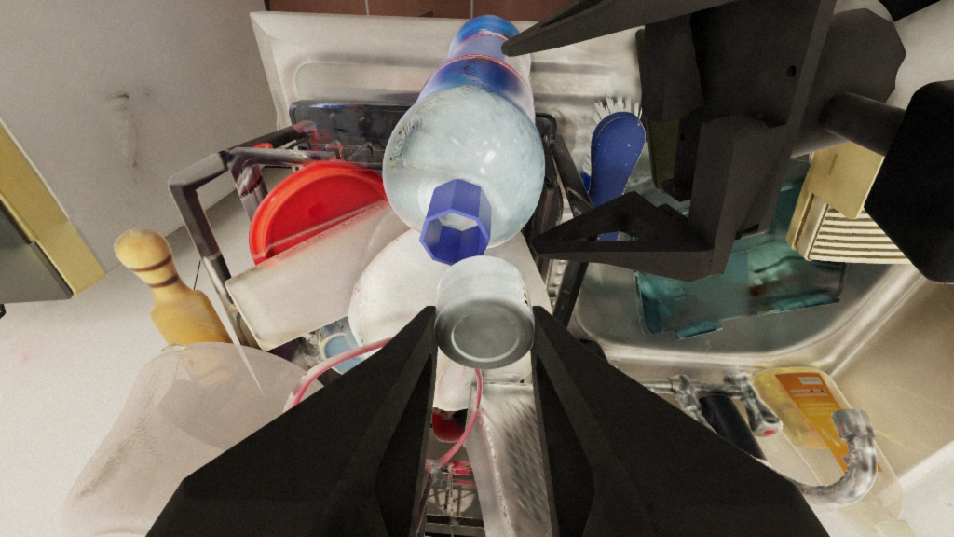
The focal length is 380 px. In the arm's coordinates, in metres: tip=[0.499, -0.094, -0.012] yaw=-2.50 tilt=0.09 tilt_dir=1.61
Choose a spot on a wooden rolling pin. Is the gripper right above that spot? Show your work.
Wooden rolling pin: at (174, 316)
Where the gripper would land: (490, 228)
Error right in the image ≈ -0.249 m
Error up in the image ≈ -0.121 m
Image right, in the arm's axes = (cos(yaw), sin(yaw)) = (cos(-2.50), sin(-2.50)) = (-0.801, -0.598)
Image up, in the arm's axes = (-sin(yaw), cos(yaw)) = (0.598, -0.801)
Move = error right × image right + error up × image up = -0.249 × (-0.801, -0.598) + (-0.121) × (0.598, -0.801) = (0.127, 0.246) m
New position = tip + move = (0.499, -0.094) + (0.127, 0.246) = (0.626, 0.152) m
Distance to move = √(0.127² + 0.246²) = 0.277 m
Lined up (within 0.02 m)? 0.277 ≥ 0.02, so no
